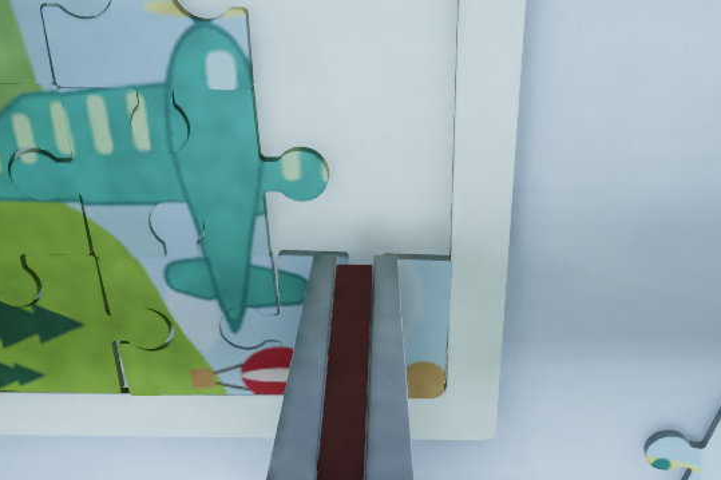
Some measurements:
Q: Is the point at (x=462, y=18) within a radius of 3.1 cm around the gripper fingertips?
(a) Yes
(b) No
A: (b)
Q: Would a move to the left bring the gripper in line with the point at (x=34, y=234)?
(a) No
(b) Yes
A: (b)
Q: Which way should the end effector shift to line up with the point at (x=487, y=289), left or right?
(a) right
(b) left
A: (a)
